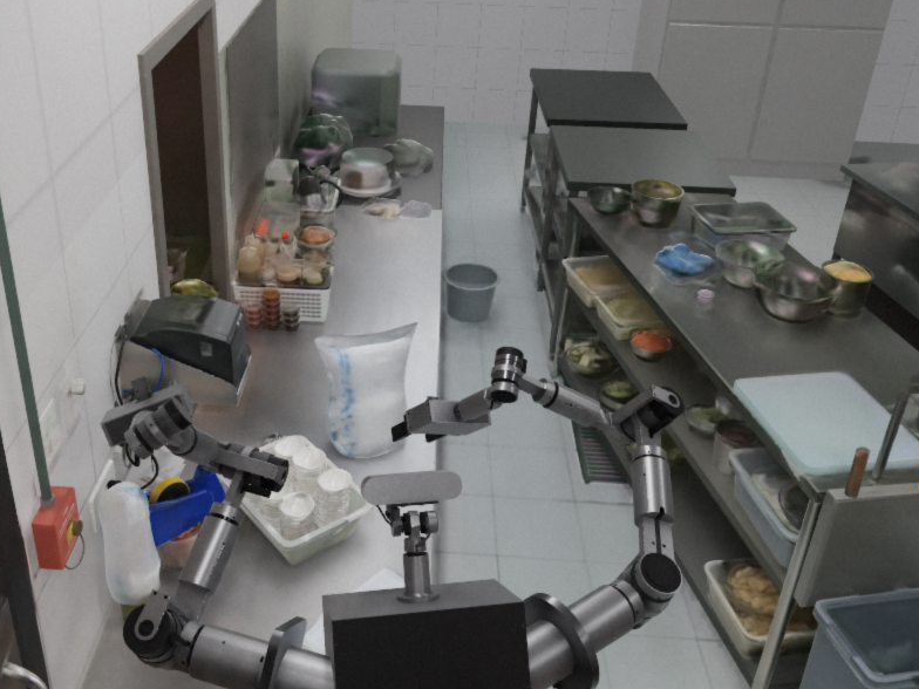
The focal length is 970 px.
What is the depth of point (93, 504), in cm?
177.1
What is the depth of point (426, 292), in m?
3.121
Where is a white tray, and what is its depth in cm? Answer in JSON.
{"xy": [295, 551], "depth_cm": 201.1}
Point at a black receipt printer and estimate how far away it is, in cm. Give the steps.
Location: (174, 321)
Edge pixels: (147, 306), (247, 352)
Size in the image = √((247 − 147)² + (352 − 306)²) = 110 px
Actual size ≈ 22.2 cm
Distance from the camera = focal length × actual size / size in the image = 970 × 22.2 / 110 = 195.8 cm
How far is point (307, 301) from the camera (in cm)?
290.5
